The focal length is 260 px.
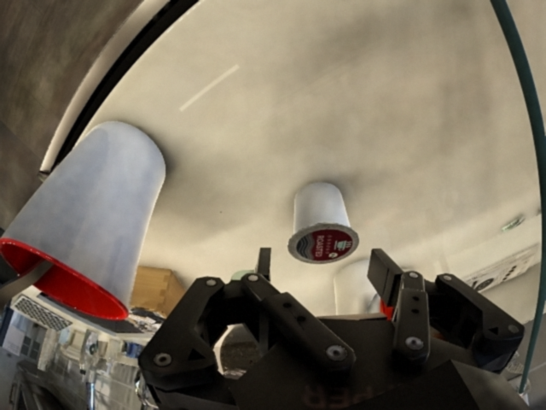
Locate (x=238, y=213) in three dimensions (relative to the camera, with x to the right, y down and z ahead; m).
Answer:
(-0.030, 0.007, 0.223)

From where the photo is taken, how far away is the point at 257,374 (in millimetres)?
64

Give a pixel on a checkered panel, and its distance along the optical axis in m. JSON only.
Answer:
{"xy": [52, 320], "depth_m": 0.804}

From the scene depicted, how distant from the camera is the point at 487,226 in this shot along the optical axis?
231 mm

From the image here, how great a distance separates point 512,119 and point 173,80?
0.249 m

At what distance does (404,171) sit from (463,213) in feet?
0.351

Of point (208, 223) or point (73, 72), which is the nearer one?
point (208, 223)

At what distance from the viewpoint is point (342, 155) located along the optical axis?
17.5 cm

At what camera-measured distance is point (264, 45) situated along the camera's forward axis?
0.397 feet

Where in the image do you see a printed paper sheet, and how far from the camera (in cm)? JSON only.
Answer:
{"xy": [505, 269], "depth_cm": 31.5}

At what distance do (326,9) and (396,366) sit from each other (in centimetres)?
15.6

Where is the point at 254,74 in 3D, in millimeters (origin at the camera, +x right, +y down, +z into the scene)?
(-10, -74, 134)

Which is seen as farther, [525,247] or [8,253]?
[525,247]

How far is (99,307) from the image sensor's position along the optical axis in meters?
0.139

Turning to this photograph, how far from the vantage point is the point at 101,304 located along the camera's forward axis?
141 mm

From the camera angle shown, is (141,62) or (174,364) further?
(141,62)

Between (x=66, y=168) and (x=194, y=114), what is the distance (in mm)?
86

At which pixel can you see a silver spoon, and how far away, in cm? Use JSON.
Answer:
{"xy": [20, 282], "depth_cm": 10.1}

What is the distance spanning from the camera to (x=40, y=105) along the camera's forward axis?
94.3cm

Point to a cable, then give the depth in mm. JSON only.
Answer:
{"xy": [537, 130], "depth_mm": 80}

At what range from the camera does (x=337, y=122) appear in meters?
0.155
